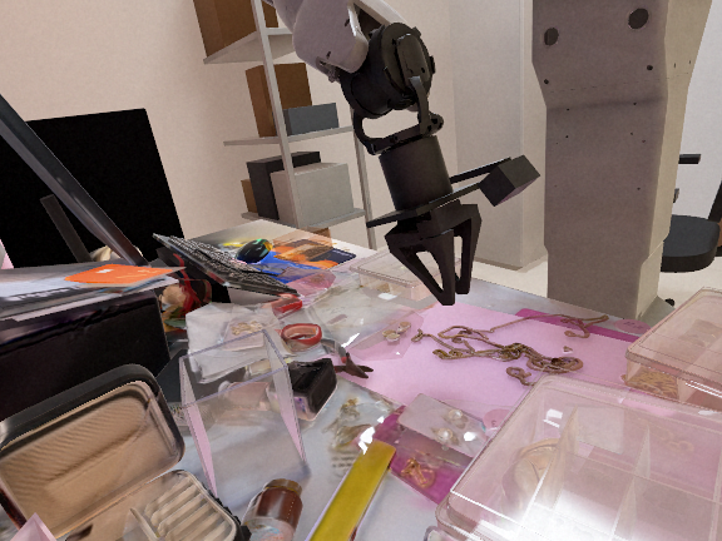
Seen from the camera, the clear acrylic container at (256,448) lies at a depth of 34.0 cm.
A straight line from the yellow plastic strip at (351,502) to the clear acrylic container at (256,448) would be 8.5 cm long.
Straight-line distance, the red scissors at (302,329) to the orange card at (92,276): 25.1 cm.
As for the yellow plastic strip at (351,502) and the red scissors at (302,329), the farther away is the red scissors.
